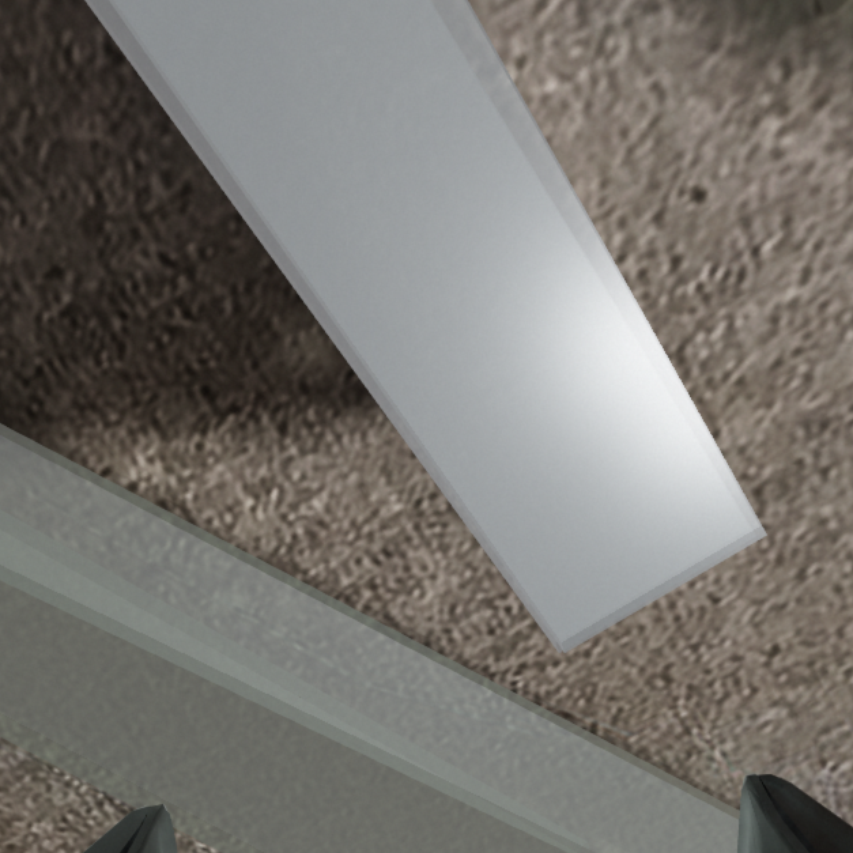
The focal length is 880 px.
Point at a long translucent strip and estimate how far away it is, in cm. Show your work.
Position in the image: (22, 539)
Opposite edges: (196, 673), (256, 557)
Apparent size = sqrt((256 - 196)**2 + (673 - 557)**2) = 131 px
Real size ~ 2.3 cm
Depth = focal length * real size / apparent size = 880 * 2.3 / 131 = 15.5 cm
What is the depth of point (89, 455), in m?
0.155
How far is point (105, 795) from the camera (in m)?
0.176
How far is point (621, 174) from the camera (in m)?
0.147
